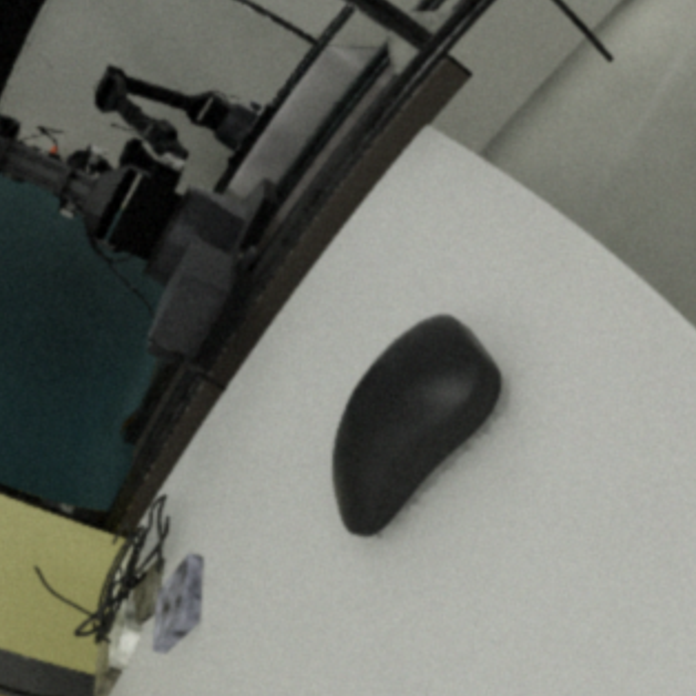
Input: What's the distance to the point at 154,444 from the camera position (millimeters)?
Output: Looking through the camera, the point at 154,444 is about 606 millimetres away.
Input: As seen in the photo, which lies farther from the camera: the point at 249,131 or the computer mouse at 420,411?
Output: Of the point at 249,131 and the computer mouse at 420,411, the one farther from the camera is the point at 249,131.
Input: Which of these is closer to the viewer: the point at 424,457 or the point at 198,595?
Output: Of the point at 424,457 and the point at 198,595, nearest the camera position is the point at 424,457.
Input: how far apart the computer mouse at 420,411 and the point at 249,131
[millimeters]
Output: The 3D distance between the computer mouse at 420,411 and the point at 249,131 comes to 1310 millimetres.
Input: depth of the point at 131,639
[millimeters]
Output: The point at 131,639 sits 426 millimetres from the camera.
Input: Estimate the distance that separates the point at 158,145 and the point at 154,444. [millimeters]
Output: The distance separating the point at 158,145 and the point at 154,444 is roughly 827 millimetres.
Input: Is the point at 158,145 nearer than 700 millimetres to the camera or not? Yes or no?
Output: No.
